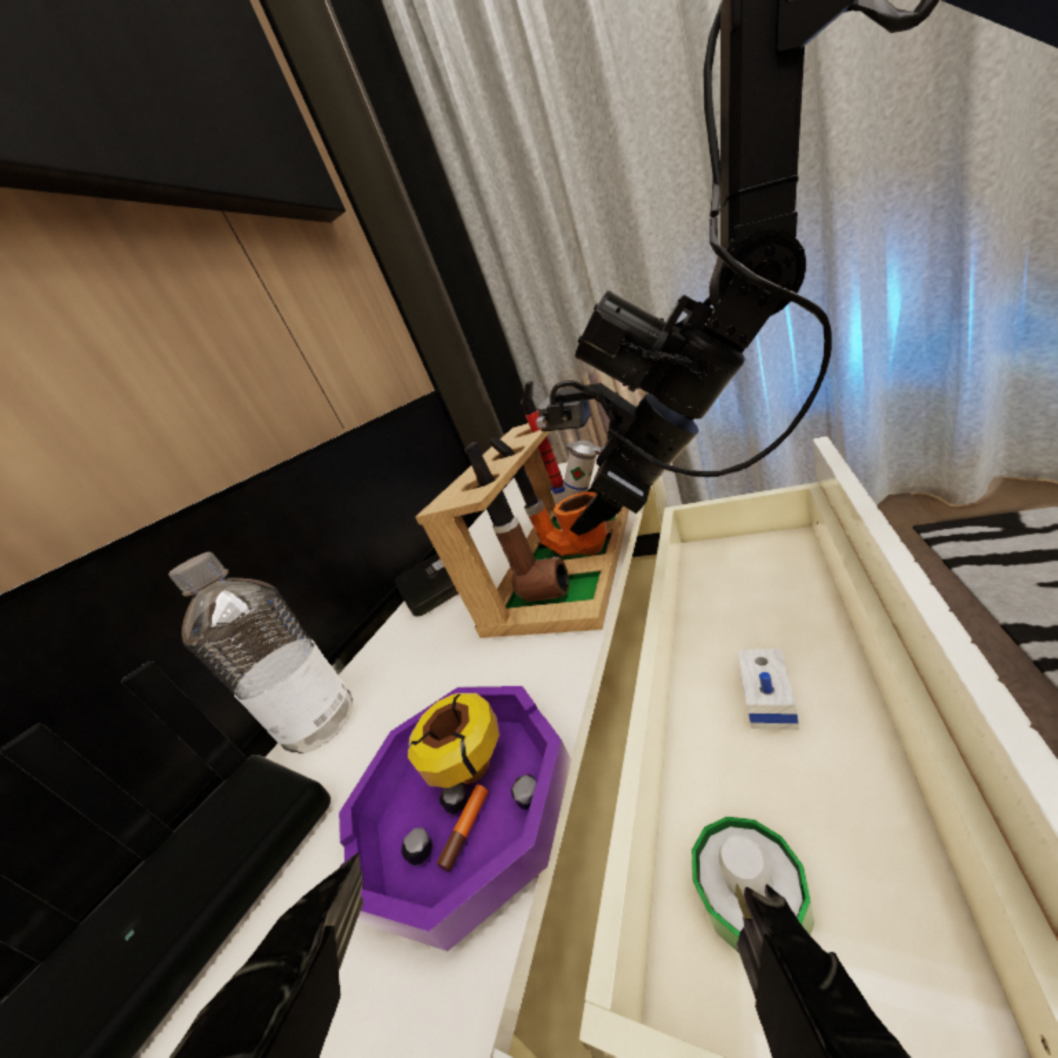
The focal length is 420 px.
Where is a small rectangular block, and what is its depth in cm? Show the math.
Pixel: (763, 706)
Endpoints: (761, 648), (775, 728)
Apparent size = √((775 - 761)² + (728 - 648)²) = 81 px
True size ≈ 6.9 cm
Depth = focal length · true size / apparent size = 420 · 6.9 / 81 = 35.8 cm
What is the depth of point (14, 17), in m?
0.331
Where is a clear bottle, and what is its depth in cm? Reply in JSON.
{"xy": [223, 635], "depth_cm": 30.3}
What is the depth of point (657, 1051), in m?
0.191
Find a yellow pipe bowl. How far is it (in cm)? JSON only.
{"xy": [452, 755], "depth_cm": 24.3}
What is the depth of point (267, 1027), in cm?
5.2
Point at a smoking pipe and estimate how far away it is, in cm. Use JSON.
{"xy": [532, 583], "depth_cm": 40.6}
